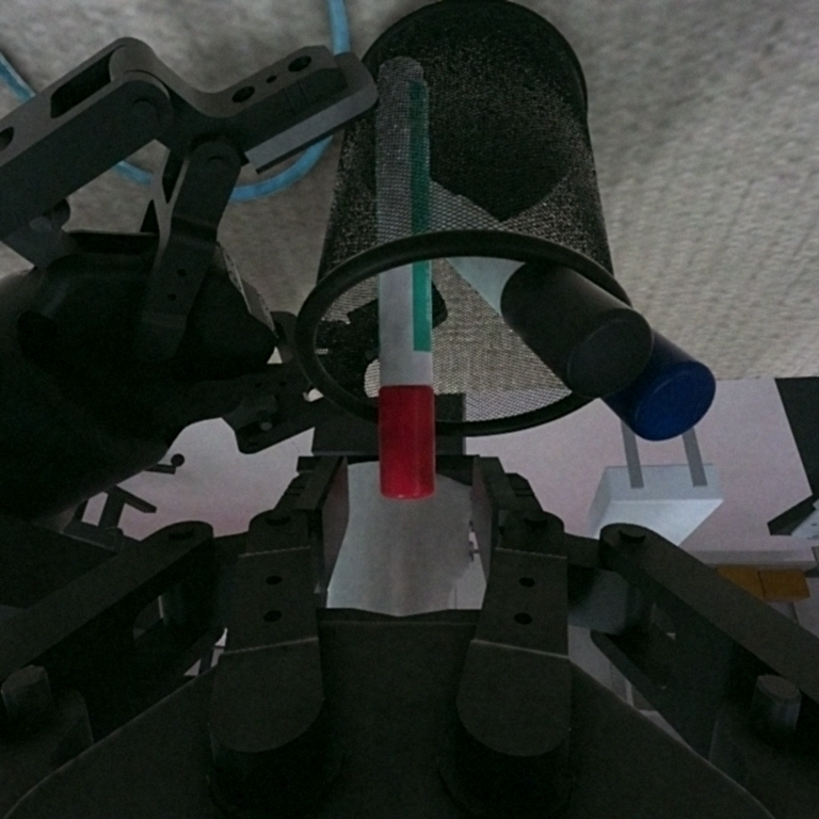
[INFO] tool tip to the black mesh pen cup near (x=550, y=95) along axis: 0.8 inches
[INFO] lateral and vertical end effector move to the black mesh pen cup near (x=550, y=95): right 1.5 inches, up 4.2 inches
[INFO] the light blue ring near (x=249, y=192) approach-axis distance ahead of gripper: 4.1 inches
